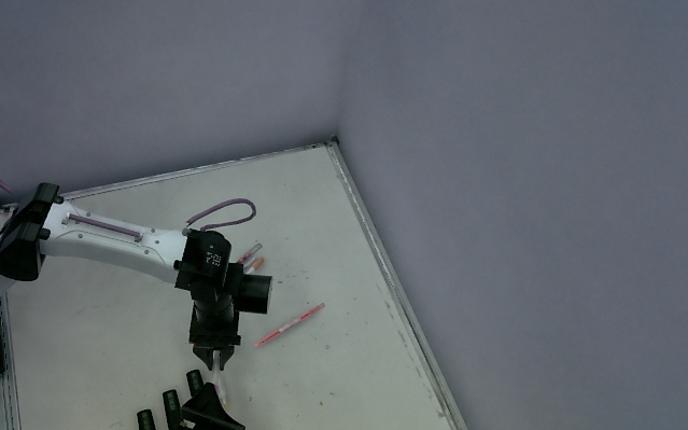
* **the surface at 641,2 camera range:** 62.2 centimetres
* **larger camera distance the thin pink pen at pixel 258,344 or the surface at 258,186:** the surface at 258,186
* **Distance (the surface at 290,246, the surface at 258,186):** 16.5 centimetres
* **nearest pick (the surface at 13,387, the surface at 290,246):** the surface at 13,387
* **sensor-to-surface at 73,64 distance:** 115.7 centimetres
